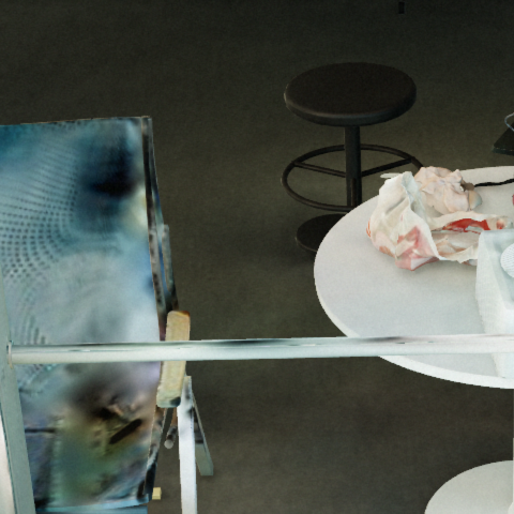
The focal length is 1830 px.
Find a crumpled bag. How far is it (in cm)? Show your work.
Position in the image: (453, 197)
Opposite edges: (429, 205), (462, 176)
Apparent size = sqrt((462 - 429)**2 + (205 - 176)**2) = 44 px
Actual size ~ 10.7 cm
Depth = focal length * actual size / apparent size = 1830 * 10.7 / 44 = 445.0 cm
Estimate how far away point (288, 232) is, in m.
6.007
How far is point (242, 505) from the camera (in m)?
4.710
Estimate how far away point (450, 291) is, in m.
4.140
